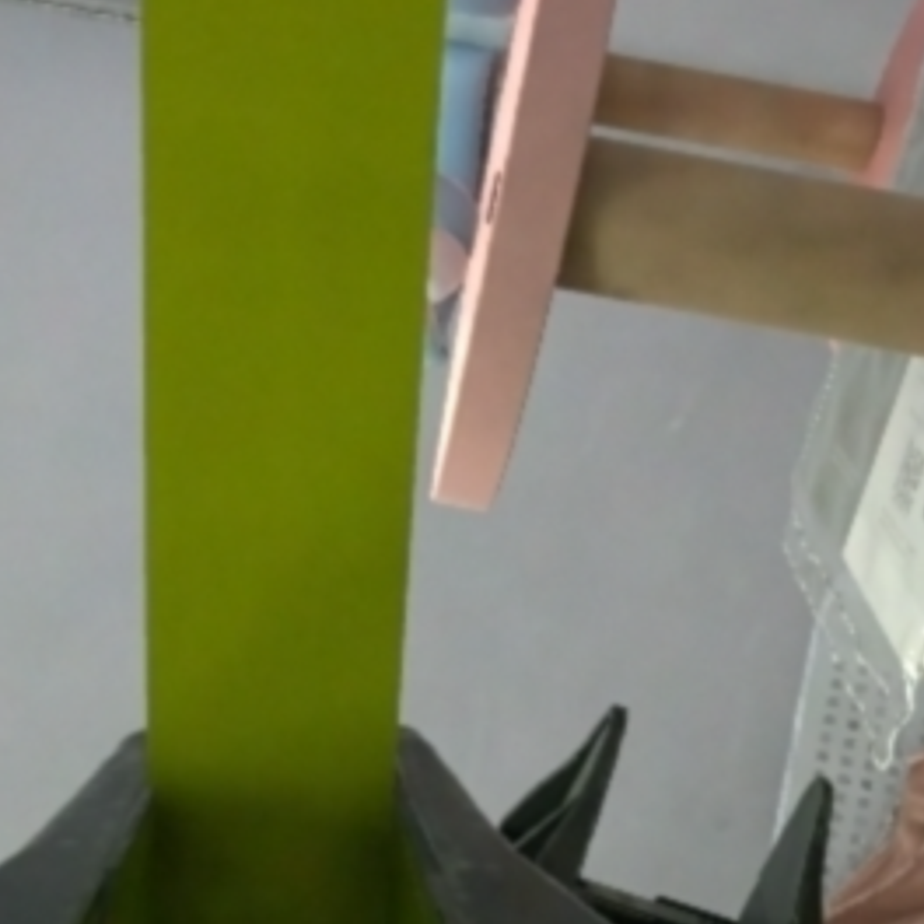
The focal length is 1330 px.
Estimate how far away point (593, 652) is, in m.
0.91
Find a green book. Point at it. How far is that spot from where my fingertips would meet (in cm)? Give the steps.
Where the fingertips would meet: at (280, 694), depth ~ 13.8 cm
Green book: at (281, 848), depth ~ 12.2 cm
Forward = object depth - fingertip depth = 12.2 - 13.8 = -1.6 cm
Right of the fingertips ~ 0.1 cm
Down from the fingertips ~ 1.3 cm
Total distance = sqrt(forward**2 + right**2 + down**2) = sqrt((-1.6)**2 + 0.1**2 + 1.3**2) = 2.1 cm
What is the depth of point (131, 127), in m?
0.94
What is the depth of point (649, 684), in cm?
90.9
